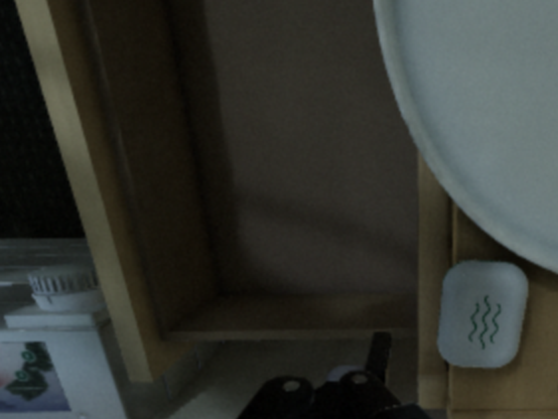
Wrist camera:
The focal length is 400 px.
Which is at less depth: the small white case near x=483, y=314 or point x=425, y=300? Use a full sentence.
Comparing how far the small white case near x=483, y=314 and point x=425, y=300 are from the camera, the nearer is the small white case near x=483, y=314.
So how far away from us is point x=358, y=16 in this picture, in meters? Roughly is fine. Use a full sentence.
Looking through the camera, point x=358, y=16 is about 0.37 m away.
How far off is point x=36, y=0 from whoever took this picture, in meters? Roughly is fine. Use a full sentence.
The camera sees point x=36, y=0 at a depth of 0.32 m.
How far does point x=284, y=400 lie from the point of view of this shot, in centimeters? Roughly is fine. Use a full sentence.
Along the camera's viewing axis, point x=284, y=400 is 10 cm out.
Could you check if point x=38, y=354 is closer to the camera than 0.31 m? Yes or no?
No
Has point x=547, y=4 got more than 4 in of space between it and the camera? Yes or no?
Yes
